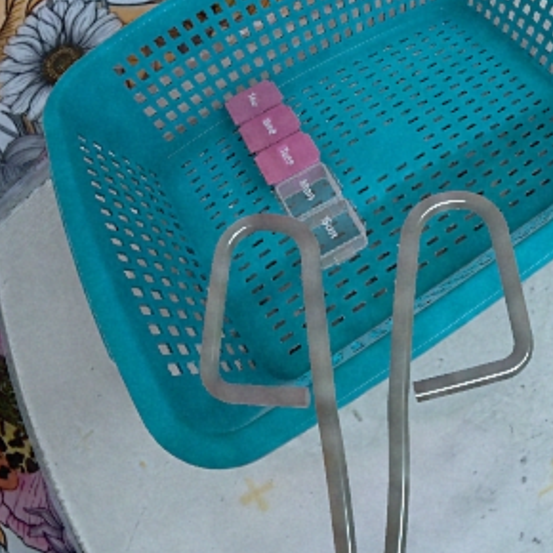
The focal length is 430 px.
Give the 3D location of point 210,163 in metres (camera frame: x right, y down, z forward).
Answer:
(-0.050, -0.083, 0.311)

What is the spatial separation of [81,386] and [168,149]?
0.186m

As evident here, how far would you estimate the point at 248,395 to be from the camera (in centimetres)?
9.6

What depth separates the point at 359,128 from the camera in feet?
0.946

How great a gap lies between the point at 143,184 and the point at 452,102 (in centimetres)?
22.2

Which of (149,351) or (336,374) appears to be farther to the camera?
(149,351)

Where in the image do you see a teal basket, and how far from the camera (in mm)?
[105, 121], 271 mm

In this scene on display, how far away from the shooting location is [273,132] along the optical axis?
277 millimetres

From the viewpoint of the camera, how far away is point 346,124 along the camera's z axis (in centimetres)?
29.2

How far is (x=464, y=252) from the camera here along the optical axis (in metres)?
0.245

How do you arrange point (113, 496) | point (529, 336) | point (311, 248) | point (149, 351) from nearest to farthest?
point (529, 336)
point (311, 248)
point (149, 351)
point (113, 496)

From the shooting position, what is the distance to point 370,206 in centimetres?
26.9

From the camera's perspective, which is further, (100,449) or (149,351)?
(100,449)

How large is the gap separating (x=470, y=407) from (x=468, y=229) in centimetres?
10.8

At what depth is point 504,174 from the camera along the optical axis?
9.91 inches

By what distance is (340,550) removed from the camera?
0.254 feet

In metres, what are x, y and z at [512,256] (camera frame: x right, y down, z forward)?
(0.054, -0.005, 0.089)

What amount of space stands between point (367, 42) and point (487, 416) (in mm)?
290
